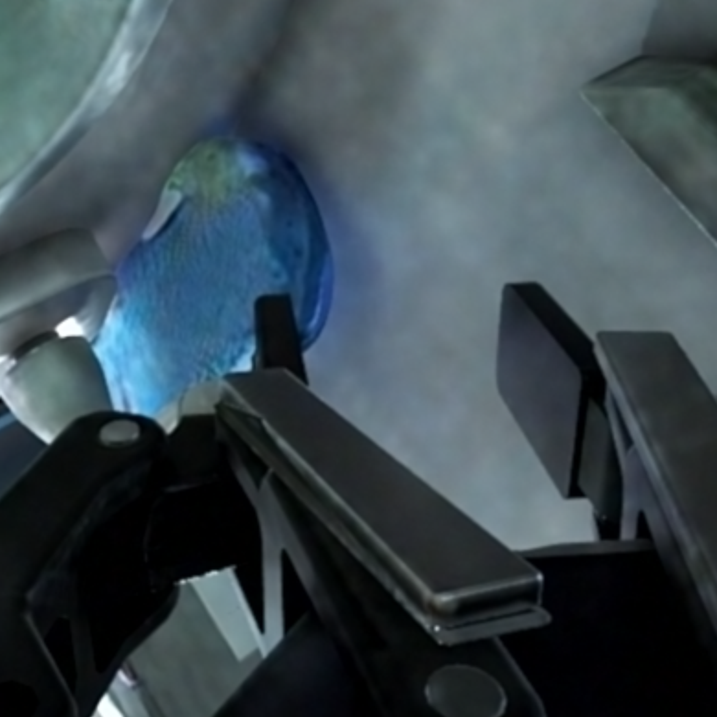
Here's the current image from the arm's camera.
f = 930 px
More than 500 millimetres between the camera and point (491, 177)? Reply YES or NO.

NO.

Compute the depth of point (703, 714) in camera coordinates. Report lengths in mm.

83 millimetres.

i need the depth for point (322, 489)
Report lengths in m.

0.090 metres.

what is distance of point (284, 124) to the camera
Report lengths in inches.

9.7 inches.

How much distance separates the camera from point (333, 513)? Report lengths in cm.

8.7 centimetres.

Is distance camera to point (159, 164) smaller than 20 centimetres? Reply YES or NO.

NO.

